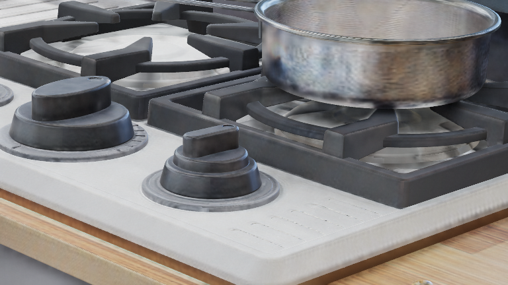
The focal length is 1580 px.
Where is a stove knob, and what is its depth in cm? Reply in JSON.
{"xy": [75, 102], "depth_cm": 60.1}
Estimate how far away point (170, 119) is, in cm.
62.9
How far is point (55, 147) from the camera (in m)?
0.59
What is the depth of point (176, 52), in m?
0.72
